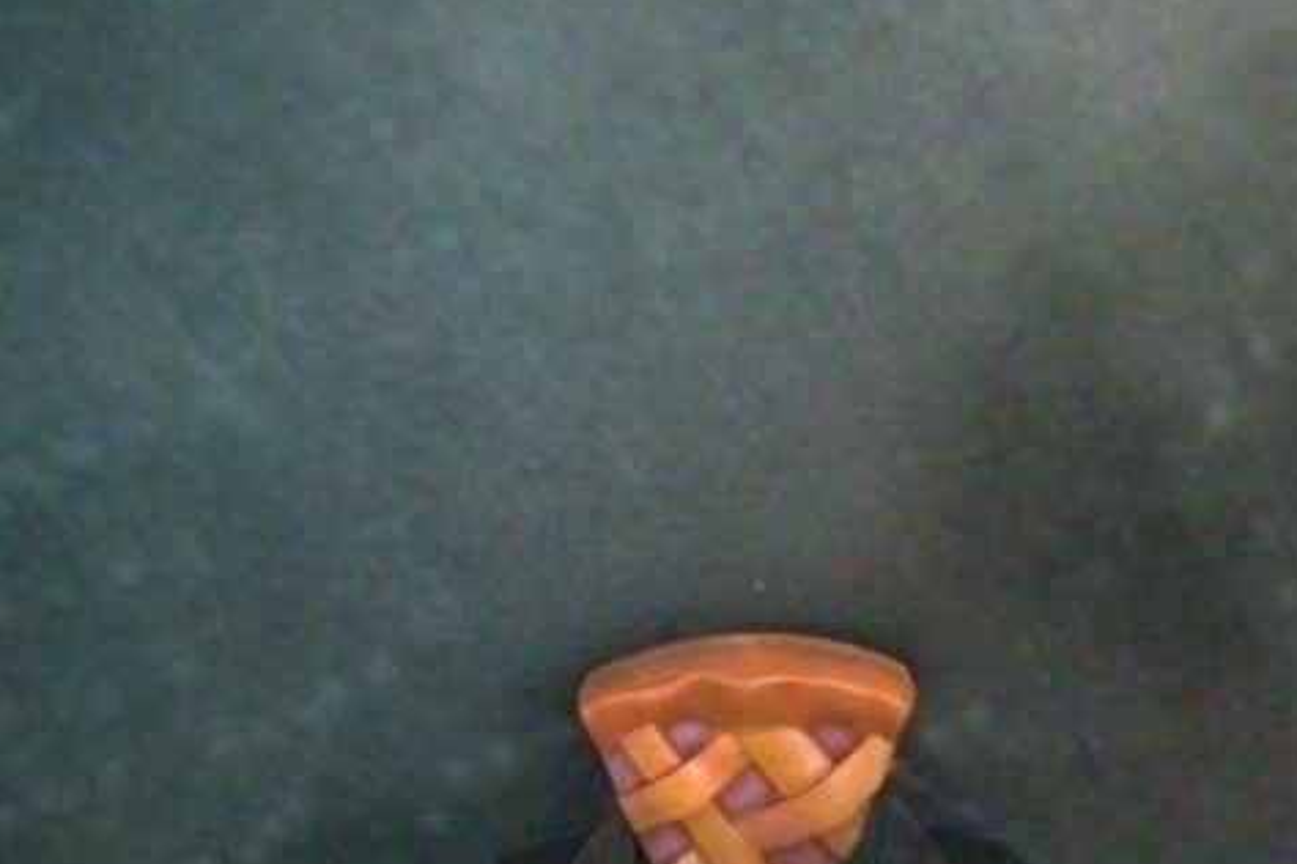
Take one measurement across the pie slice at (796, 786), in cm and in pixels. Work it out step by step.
Real span ≈ 4.8 cm
Opposite edges: (647, 855), (896, 741)
Span in pixels = √((896 - 647)² + (855 - 741)²) = 274 px
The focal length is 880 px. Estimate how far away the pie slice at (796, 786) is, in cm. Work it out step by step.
Depth = focal length · real span / span in pixels = 880 · 4.8 / 274 = 15.4 cm
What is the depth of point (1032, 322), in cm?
16.8
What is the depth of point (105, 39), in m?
0.162
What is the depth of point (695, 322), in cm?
16.8
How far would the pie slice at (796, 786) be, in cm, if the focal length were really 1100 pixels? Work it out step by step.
Depth = focal length · real span / span in pixels = 1100 · 4.8 / 274 = 19.3 cm
